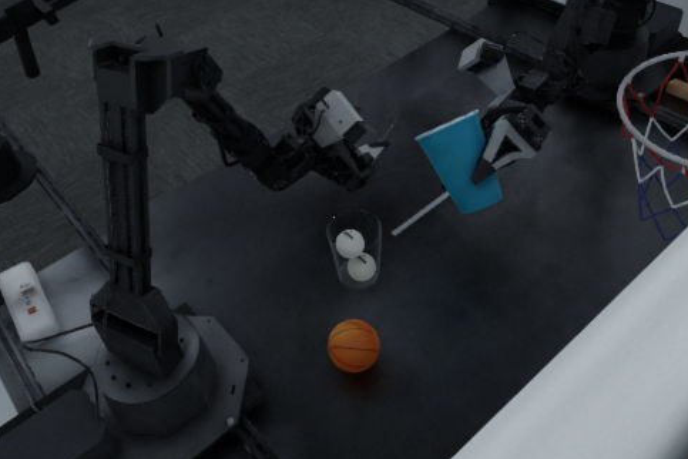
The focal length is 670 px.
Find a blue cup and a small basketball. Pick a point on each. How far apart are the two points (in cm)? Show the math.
Blue cup: at (450, 154), depth ≈ 84.4 cm
Small basketball: at (349, 354), depth ≈ 79.9 cm
Difference in the image plane ≈ 27.2 cm
Depth difference = 84.4 - 79.9 = 4.5 cm
Distance = √(difference in the image plane² + depth difference²) = √(27.2² + 4.5²) = 27.6 cm
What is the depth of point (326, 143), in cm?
92.8
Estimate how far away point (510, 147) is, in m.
0.879
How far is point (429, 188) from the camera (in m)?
1.063
